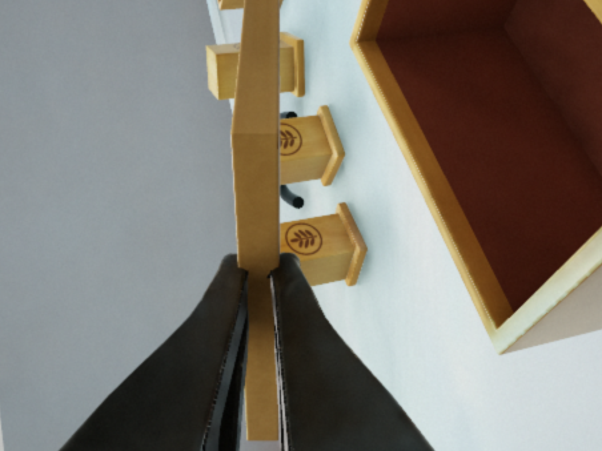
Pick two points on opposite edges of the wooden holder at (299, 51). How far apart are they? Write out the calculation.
Real span ≈ 6.1 cm
Edge pixels: (290, 33), (303, 96)
Span in the image = √((303 − 290)² + (96 − 33)²) = 64 px
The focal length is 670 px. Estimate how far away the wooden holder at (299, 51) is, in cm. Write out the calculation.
Depth = focal length × real span / span in the image = 670 × 6.1 / 64 = 63.9 cm
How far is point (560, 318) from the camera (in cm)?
21.6
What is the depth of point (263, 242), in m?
0.139
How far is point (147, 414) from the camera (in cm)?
9.3
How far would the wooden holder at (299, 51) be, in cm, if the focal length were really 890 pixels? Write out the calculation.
Depth = focal length × real span / span in the image = 890 × 6.1 / 64 = 84.8 cm
